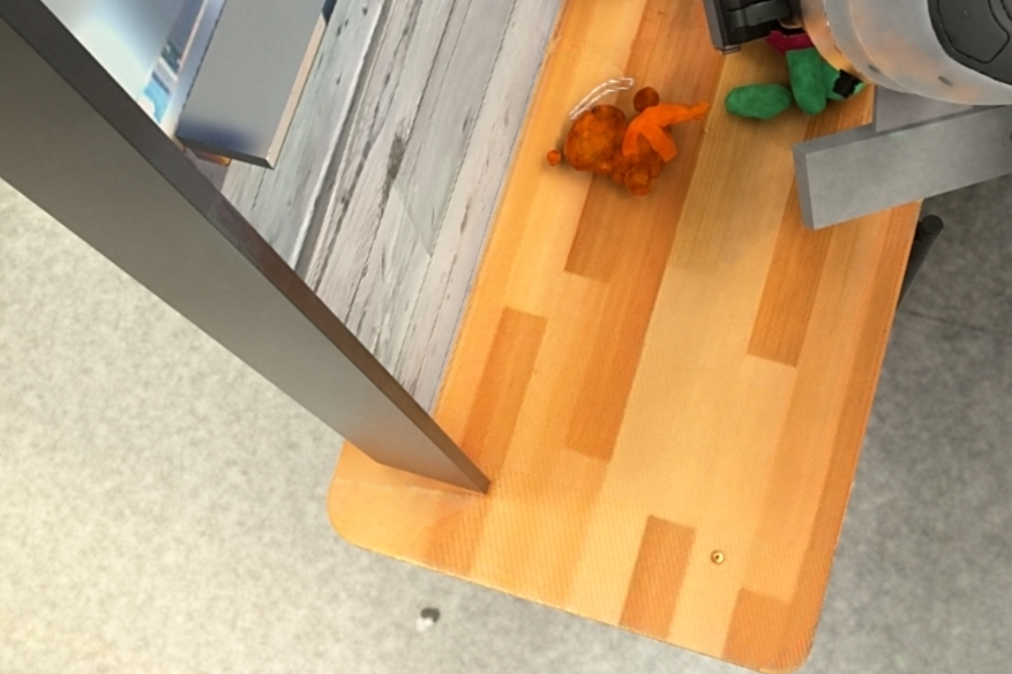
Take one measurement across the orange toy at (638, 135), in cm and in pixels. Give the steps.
Actual size: about 7.0 cm
Edge pixels: (574, 108), (675, 151)
Size in the image = sqrt((675 - 574)^2 + (151 - 108)^2) = 110 px
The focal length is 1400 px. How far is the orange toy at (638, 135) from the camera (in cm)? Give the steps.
Depth = focal length * actual size / size in the image = 1400 * 7.0 / 110 = 89.1 cm
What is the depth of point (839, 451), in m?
0.81
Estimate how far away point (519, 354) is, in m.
0.85
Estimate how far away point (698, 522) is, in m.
0.81
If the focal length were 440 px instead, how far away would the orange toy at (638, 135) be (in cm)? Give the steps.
Depth = focal length * actual size / size in the image = 440 * 7.0 / 110 = 28.0 cm
